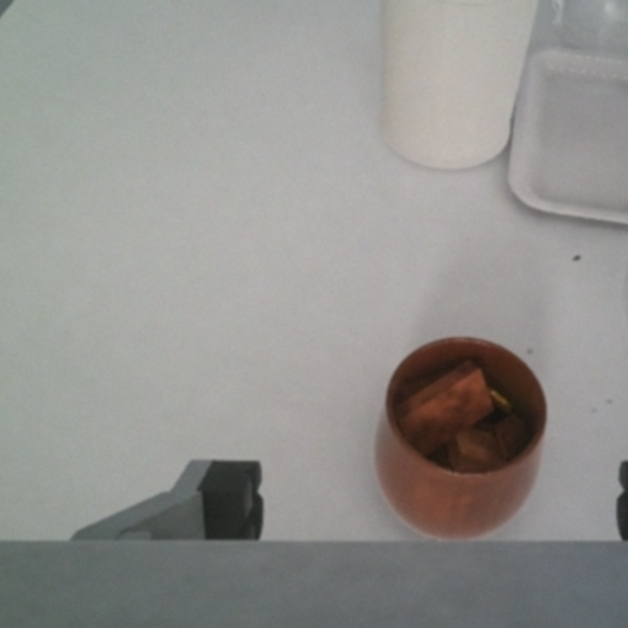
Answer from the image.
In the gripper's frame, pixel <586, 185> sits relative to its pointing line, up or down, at three centimetres up.
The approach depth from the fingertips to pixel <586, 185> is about thirty-six centimetres.
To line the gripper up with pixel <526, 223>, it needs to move seven centimetres to the right.
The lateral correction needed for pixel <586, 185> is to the right.
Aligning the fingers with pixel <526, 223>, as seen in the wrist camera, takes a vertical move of one centimetre up.
